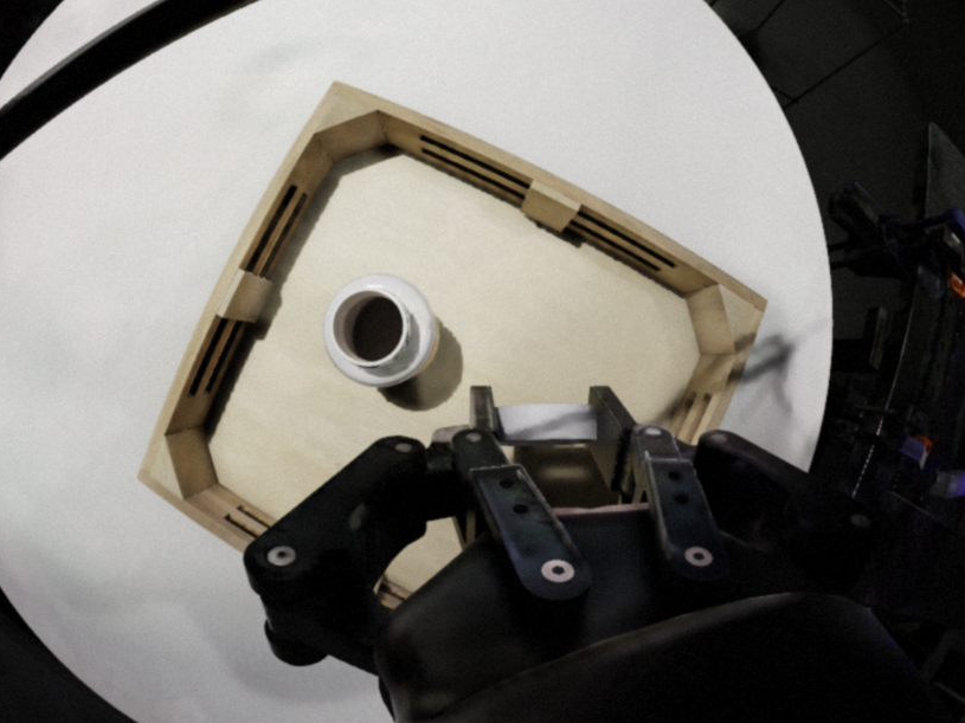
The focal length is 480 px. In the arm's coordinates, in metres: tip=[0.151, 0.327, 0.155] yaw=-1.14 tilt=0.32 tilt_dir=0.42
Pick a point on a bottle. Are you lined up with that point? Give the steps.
Bottle: pixel (374, 324)
Spot straight below the gripper: (504, 387)
Error right in the picture ~ -0.081 m
Error up in the picture ~ 0.038 m
Picture right, in the arm's axes = (cos(yaw), sin(yaw)) = (cos(-1.14), sin(-1.14)) = (0.418, -0.909)
Picture up, in the arm's axes = (-sin(yaw), cos(yaw)) = (0.909, 0.418)
Move = error right * picture right + error up * picture up = -0.081 * (0.418, -0.909) + 0.038 * (0.909, 0.418) = (0.001, 0.090) m
New position = tip + move = (0.151, 0.327) + (0.001, 0.090) = (0.152, 0.417) m
Distance to move = sqrt(0.001**2 + 0.090**2) = 0.090 m
Lined up (within 0.02 m)? 0.090 >= 0.02, so no
